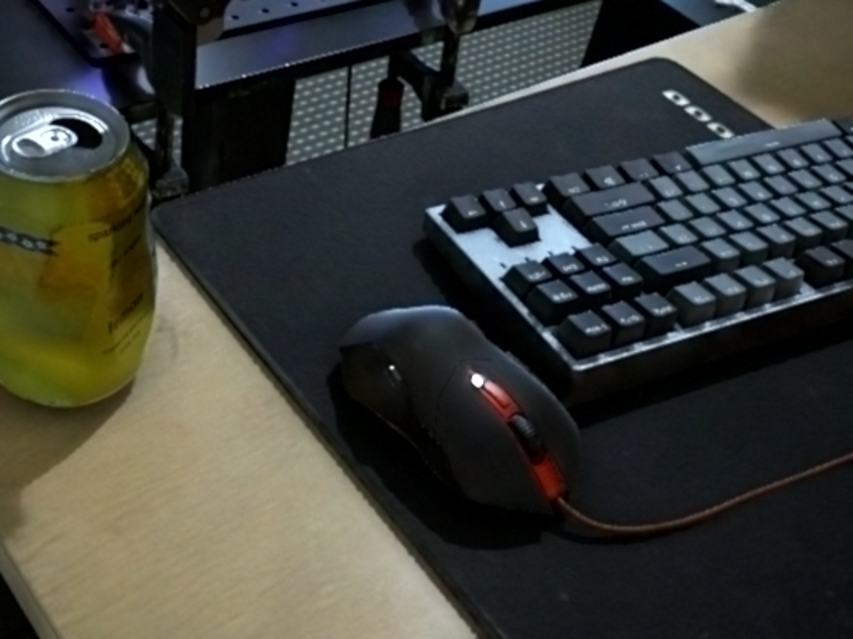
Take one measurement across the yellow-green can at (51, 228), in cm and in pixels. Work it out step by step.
Actual size: about 12.8 cm
Edge pixels: (38, 91), (69, 406)
Size in the image = sqrt((69 - 38)^2 + (406 - 91)^2) = 317 px
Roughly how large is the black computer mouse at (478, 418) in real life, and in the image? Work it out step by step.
Actual size: about 11.6 cm
Edge pixels: (370, 315), (560, 497)
Size in the image = sqrt((560 - 370)^2 + (497 - 315)^2) = 263 px
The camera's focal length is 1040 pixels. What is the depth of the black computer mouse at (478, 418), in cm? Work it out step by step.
Depth = focal length * actual size / size in the image = 1040 * 11.6 / 263 = 45.9 cm
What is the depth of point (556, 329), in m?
0.47
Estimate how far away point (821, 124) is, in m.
0.63
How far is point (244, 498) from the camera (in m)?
0.42
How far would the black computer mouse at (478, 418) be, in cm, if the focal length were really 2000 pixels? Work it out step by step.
Depth = focal length * actual size / size in the image = 2000 * 11.6 / 263 = 88.2 cm
